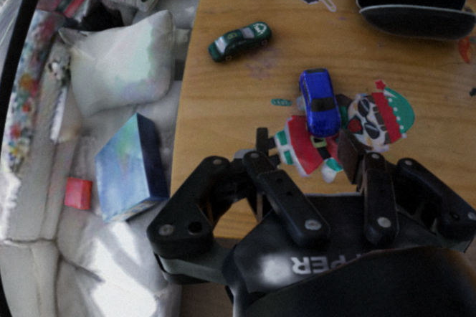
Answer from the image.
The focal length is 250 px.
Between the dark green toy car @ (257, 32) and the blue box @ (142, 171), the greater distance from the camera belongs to the blue box.
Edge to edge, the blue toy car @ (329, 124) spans 1.2 in.
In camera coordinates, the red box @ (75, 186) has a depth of 32.2 in.
